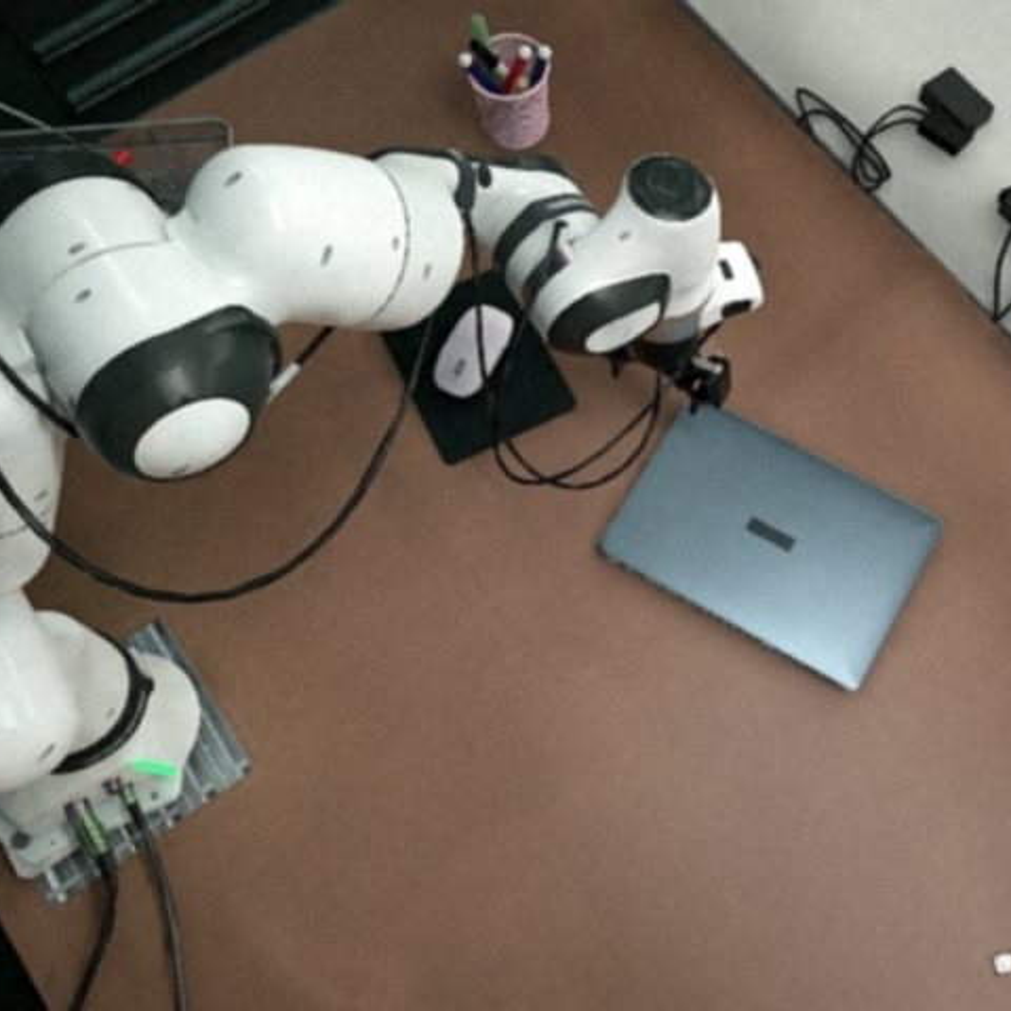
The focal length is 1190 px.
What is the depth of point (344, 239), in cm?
71.5
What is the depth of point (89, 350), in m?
0.654
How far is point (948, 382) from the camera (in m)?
1.329
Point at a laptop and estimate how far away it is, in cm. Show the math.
Pixel: (704, 542)
Opposite edges: (642, 472), (901, 608)
Apparent size = sqrt((901 - 642)**2 + (608 - 472)**2) = 293 px
Real size ~ 30.3 cm
Distance = focal length * real size / apparent size = 1190 * 30.3 / 293 = 123.1 cm
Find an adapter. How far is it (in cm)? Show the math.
Pixel: (944, 89)
Opposite edges: (930, 77), (981, 128)
Apparent size = sqrt((981 - 930)**2 + (128 - 77)**2) = 72 px
Real size ~ 8.7 cm
Distance = focal length * real size / apparent size = 1190 * 8.7 / 72 = 143.8 cm
